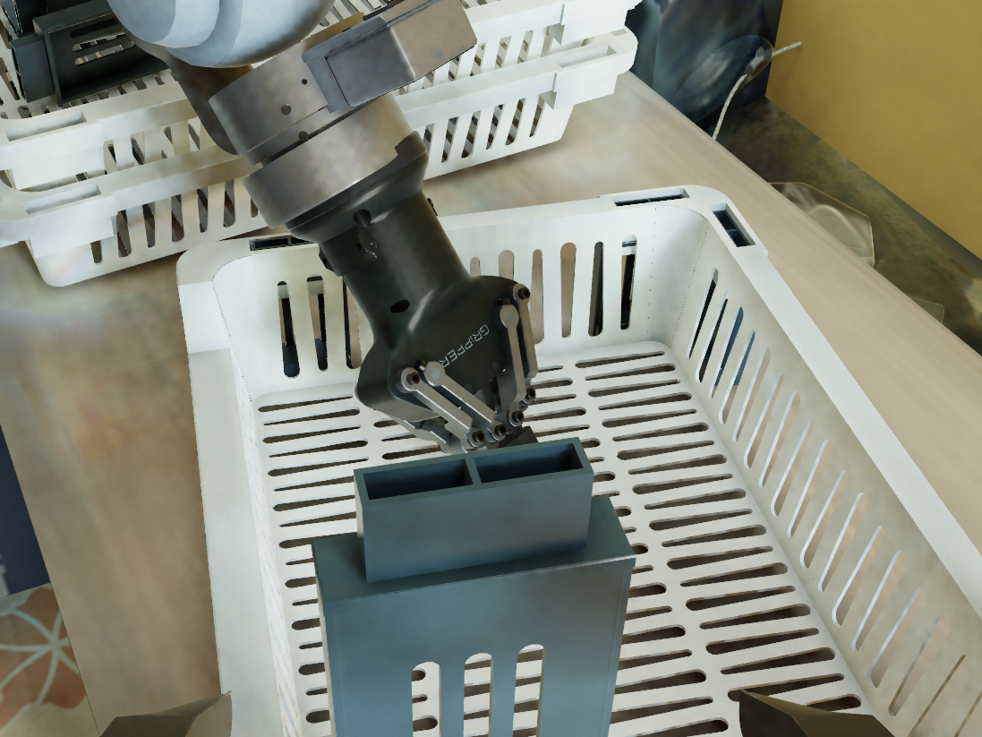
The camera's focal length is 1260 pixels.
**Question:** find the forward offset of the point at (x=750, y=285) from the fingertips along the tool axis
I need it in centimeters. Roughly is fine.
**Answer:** Roughly 39 cm.

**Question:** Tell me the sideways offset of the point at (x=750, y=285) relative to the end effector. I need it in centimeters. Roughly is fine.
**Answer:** Best guess: 15 cm right.

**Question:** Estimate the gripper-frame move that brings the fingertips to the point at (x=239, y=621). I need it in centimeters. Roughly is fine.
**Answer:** You'd move 8 cm left, 6 cm down and 26 cm forward.

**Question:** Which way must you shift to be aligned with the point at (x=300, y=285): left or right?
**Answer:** Should be left.

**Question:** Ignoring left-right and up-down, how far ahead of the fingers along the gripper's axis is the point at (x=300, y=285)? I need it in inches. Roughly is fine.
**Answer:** 17 in in the pointing direction.

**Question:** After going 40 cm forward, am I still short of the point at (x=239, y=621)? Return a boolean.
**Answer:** False

